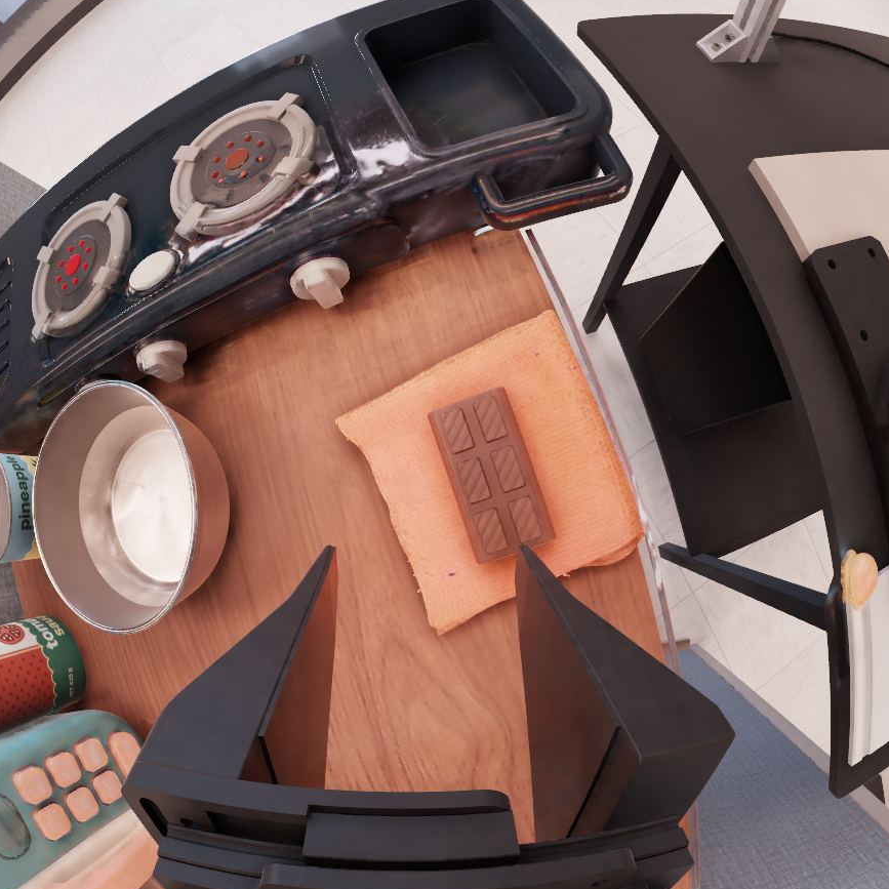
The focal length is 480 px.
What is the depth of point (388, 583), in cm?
21.0
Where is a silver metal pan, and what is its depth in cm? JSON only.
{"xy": [130, 564], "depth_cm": 23.8}
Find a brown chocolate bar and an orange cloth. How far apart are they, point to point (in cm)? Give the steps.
Brown chocolate bar: pixel (467, 451), depth ≈ 18.5 cm
Orange cloth: pixel (429, 533), depth ≈ 19.8 cm
Gap across the image ≈ 3.7 cm
Depth gap = 19.8 - 18.5 = 1.3 cm
Distance = √(gap across the image² + depth gap²) = √(3.7² + 1.3²) = 3.9 cm
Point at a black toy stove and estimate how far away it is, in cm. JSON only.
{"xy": [248, 149], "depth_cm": 18.4}
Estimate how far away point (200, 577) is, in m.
0.20
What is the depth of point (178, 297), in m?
0.19
